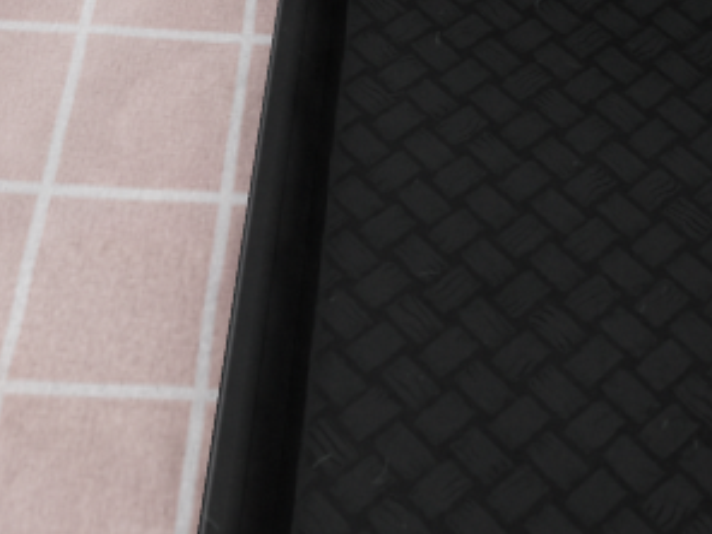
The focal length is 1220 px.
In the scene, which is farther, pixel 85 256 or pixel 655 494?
pixel 85 256

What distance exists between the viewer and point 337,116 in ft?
0.906

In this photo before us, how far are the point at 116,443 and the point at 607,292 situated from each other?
0.338 ft

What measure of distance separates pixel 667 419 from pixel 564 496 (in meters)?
0.027

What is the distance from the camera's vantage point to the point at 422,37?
0.951 feet

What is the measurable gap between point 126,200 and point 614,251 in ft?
0.348

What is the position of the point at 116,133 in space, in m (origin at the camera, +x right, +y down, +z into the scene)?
(-0.054, -0.030, 0.277)

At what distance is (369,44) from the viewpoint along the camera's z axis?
0.288m

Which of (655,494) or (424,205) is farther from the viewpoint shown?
(424,205)

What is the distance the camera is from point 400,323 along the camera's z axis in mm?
247

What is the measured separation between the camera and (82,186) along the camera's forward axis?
269mm

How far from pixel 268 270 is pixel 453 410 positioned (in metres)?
0.045

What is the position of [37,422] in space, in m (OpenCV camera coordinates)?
(-0.061, 0.030, 0.239)

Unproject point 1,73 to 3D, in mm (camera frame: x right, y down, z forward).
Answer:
(-82, -45, 286)

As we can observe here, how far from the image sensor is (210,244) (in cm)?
26.2

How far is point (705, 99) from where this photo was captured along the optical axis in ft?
0.922

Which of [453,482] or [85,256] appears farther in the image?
[85,256]

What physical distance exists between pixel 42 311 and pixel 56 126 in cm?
4.8

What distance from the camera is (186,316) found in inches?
9.93

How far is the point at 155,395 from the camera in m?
0.243

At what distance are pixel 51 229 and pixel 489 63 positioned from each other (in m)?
0.106
